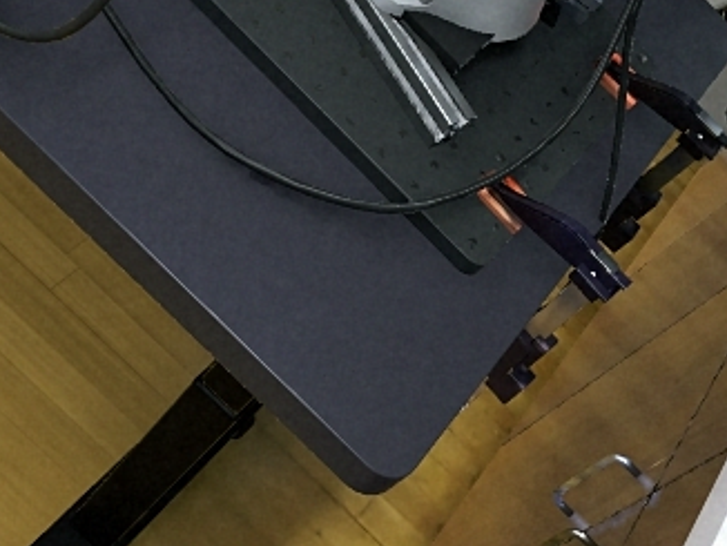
depth from camera for the point at (65, 150)

approximately 63.2 centimetres

Is the point at (30, 112) nearer the camera than the point at (536, 208) is? True or false?

true

The point at (331, 215) vs the point at (114, 368): is the first one nearer the camera? True or false?

true

